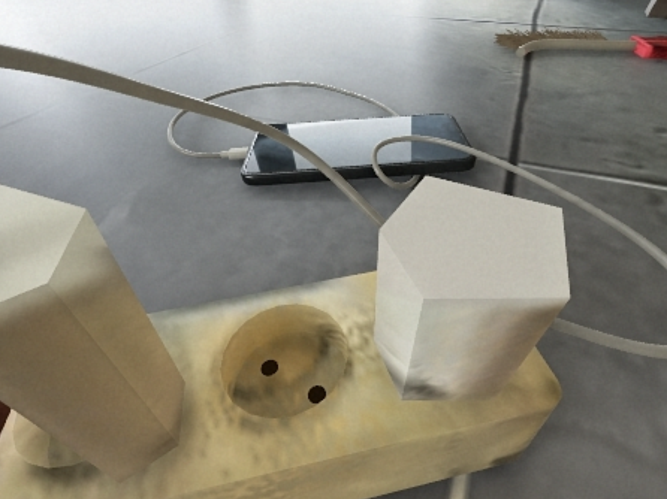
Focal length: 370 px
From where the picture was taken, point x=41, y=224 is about 62 mm away.
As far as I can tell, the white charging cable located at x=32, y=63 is 66 mm from the camera.
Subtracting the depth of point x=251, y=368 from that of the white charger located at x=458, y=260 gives -61 mm.
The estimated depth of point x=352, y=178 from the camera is 246 mm.
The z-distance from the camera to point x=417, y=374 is 87 mm.
